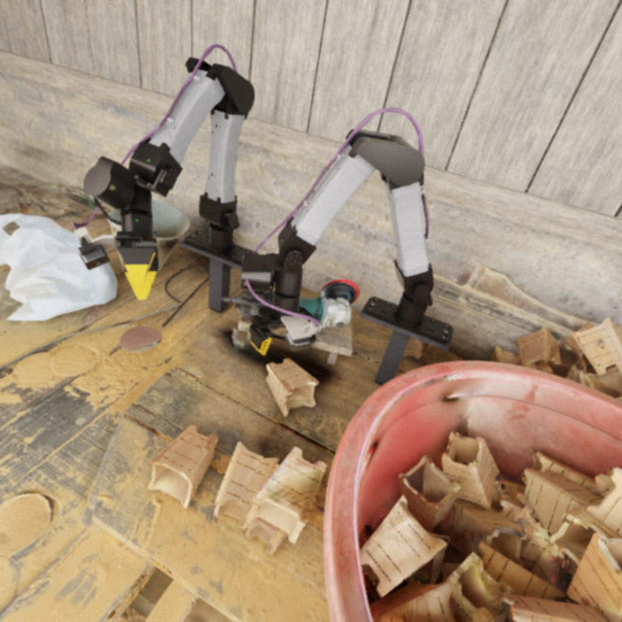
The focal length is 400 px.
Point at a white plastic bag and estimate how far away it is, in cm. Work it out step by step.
Location: (42, 245)
Edge pixels: (30, 215), (57, 315)
Size in pixels = √((57 - 30)² + (315 - 215)²) = 104 px
Physical size ≈ 26.6 cm
Distance = focal length · physical size / size in pixels = 400 · 26.6 / 104 = 102.3 cm
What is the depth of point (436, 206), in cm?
108.6
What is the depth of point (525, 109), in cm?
90.3
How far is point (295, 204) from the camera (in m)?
1.254
